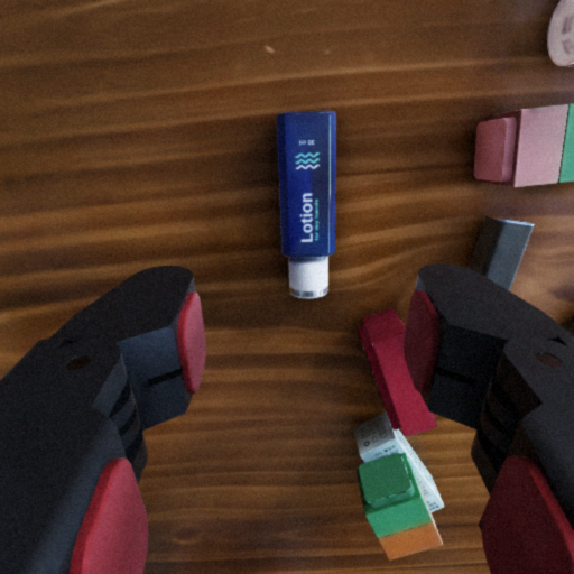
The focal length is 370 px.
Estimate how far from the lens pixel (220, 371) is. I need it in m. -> 0.235 meters
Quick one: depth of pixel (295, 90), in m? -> 0.181 meters
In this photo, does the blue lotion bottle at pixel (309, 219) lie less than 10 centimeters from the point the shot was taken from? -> No
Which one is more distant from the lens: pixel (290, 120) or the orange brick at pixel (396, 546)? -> The orange brick at pixel (396, 546)
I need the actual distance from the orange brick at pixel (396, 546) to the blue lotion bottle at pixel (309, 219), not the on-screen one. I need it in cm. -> 18.5 centimeters
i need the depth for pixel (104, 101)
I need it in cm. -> 18.4 centimeters
